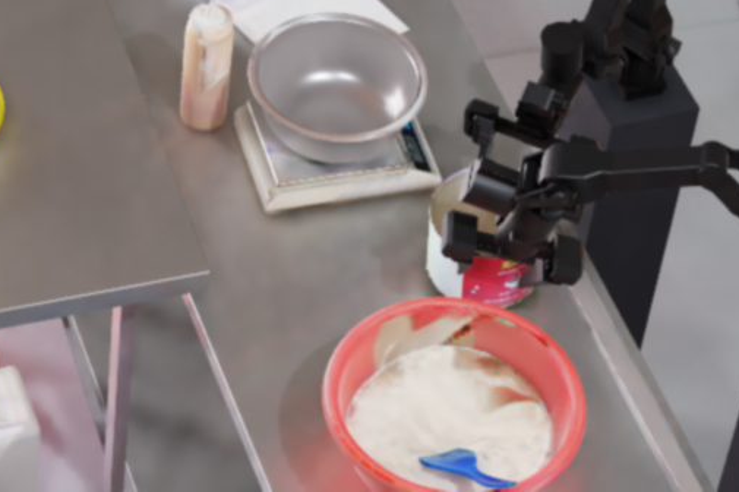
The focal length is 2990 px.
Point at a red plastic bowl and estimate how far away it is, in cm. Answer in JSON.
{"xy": [512, 343], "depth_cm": 379.6}
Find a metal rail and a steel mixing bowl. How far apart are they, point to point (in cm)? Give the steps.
Metal rail: pixel (634, 393), depth ≈ 386.6 cm
Steel mixing bowl: pixel (322, 69), depth ≈ 414.1 cm
Gap across the image ≈ 58.5 cm
Depth gap = 414.1 − 386.6 = 27.5 cm
Straight-line distance = √(gap across the image² + depth gap²) = √(58.5² + 27.5²) = 64.6 cm
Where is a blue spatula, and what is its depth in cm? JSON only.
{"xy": [469, 467], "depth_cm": 366.0}
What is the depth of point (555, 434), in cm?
374.0
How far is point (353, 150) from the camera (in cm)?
398.2
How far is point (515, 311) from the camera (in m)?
3.969
